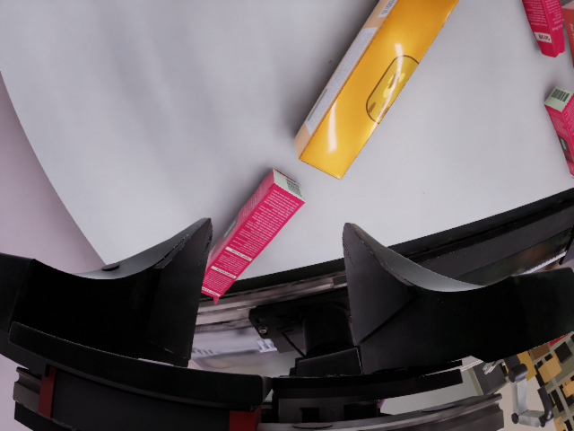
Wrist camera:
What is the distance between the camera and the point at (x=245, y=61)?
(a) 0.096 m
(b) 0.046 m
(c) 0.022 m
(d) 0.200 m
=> (d) 0.200 m
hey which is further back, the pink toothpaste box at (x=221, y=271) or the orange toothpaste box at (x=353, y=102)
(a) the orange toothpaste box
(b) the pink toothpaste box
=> (b) the pink toothpaste box
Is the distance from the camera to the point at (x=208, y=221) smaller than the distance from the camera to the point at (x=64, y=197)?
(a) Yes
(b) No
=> (a) Yes
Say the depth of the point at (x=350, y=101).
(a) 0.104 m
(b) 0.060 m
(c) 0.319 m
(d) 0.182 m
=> (d) 0.182 m
